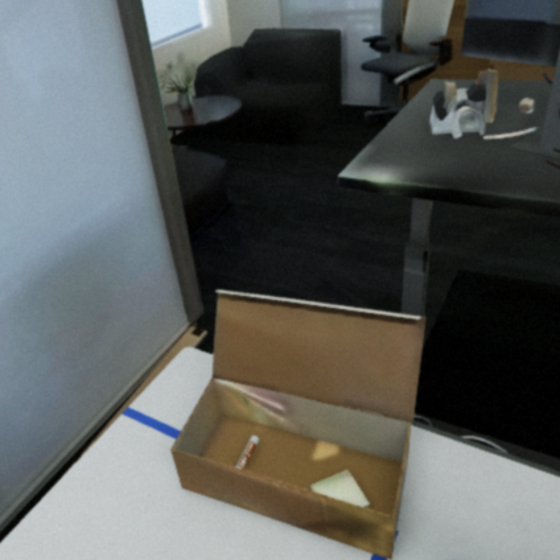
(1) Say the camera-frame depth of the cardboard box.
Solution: 105 centimetres
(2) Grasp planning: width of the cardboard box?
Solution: 41 centimetres
